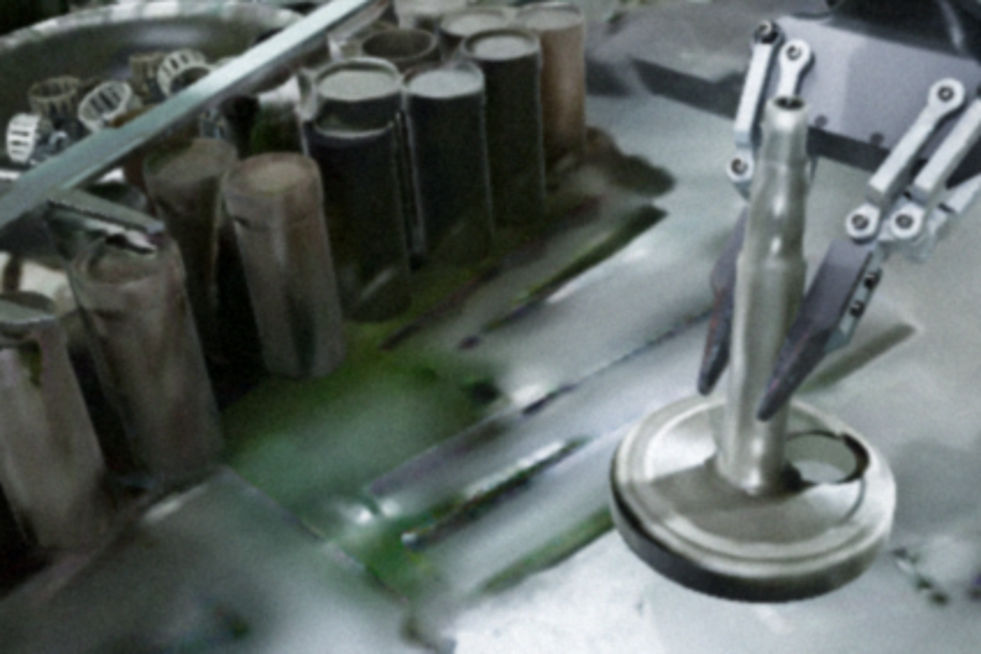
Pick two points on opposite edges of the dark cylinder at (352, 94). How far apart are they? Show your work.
True span ≈ 3.9 cm
Endpoints: (314, 94), (403, 94)
Span in pixels = 403 - 314 = 89 px
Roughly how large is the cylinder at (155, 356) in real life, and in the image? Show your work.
True span ≈ 10.2 cm
Endpoints: (115, 233), (194, 471)
Span in pixels = √((194 - 115)² + (471 - 233)²) = 251 px
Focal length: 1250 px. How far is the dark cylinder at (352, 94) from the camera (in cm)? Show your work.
Depth = focal length · true span / span in pixels = 1250 · 3.9 / 89 = 54.8 cm
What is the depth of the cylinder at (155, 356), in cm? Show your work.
Depth = focal length · true span / span in pixels = 1250 · 10.2 / 251 = 50.8 cm
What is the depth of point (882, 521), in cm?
40.3
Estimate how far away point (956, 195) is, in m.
0.394
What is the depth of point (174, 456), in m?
0.505
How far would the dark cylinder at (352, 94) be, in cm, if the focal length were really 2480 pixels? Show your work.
Depth = focal length · true span / span in pixels = 2480 · 3.9 / 89 = 108.7 cm
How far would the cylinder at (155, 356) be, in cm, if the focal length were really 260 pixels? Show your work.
Depth = focal length · true span / span in pixels = 260 · 10.2 / 251 = 10.6 cm
